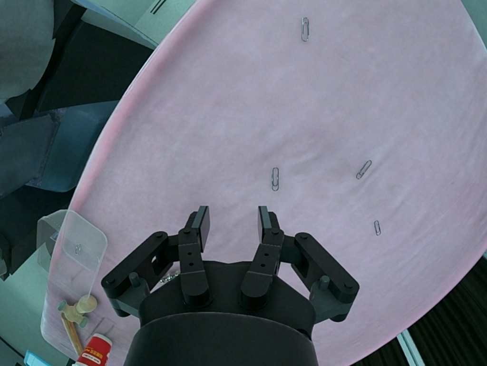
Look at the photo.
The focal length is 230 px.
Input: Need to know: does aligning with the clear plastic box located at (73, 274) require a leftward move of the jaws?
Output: Yes.
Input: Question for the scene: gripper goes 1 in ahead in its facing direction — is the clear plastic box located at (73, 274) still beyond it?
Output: Yes.
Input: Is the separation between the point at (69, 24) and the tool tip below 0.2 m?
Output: No.
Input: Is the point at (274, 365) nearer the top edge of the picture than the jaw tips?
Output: No.
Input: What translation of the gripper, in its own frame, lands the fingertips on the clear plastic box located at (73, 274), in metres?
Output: 0.279 to the left, 0.156 down, 0.054 forward
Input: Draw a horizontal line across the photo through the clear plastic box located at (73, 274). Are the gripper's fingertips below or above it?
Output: Above.
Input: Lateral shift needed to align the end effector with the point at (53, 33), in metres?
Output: 0.214 to the left
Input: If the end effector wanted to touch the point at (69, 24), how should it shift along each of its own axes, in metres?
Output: 0.199 to the left, 0.209 up, 0.064 forward
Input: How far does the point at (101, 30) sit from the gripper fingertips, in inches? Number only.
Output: 12.0
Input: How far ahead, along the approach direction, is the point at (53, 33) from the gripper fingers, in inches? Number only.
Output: 2.0
